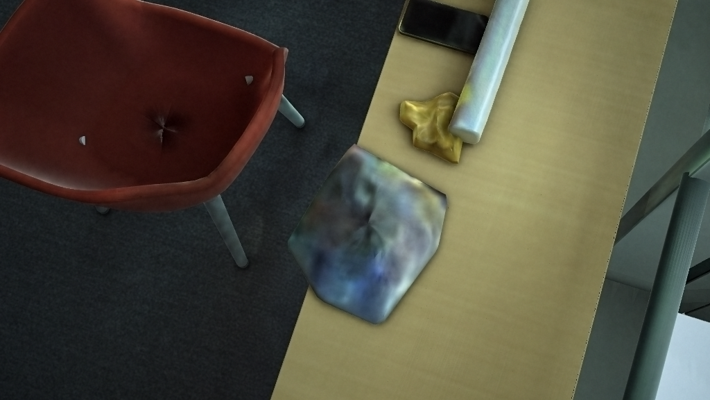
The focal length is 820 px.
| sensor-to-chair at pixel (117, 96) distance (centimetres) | 186 |
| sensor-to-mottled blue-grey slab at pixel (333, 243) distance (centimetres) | 136 |
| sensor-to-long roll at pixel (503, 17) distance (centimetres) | 139 |
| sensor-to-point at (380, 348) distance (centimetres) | 133 |
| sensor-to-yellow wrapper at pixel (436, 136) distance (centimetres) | 138 |
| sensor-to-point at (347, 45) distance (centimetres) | 222 |
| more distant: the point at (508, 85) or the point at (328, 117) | point at (328, 117) |
